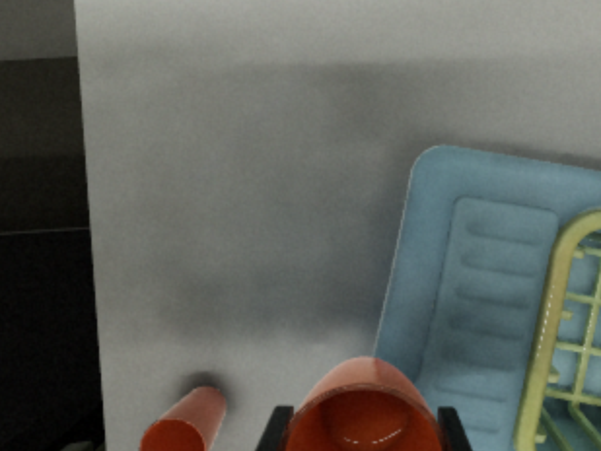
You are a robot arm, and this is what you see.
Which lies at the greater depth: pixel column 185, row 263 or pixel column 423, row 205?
pixel column 185, row 263

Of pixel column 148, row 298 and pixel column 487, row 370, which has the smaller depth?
pixel column 487, row 370

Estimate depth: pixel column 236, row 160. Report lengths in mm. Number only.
320

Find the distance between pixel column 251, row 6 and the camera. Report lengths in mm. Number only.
307

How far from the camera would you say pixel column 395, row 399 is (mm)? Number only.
186

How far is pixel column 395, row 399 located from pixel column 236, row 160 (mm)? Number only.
201

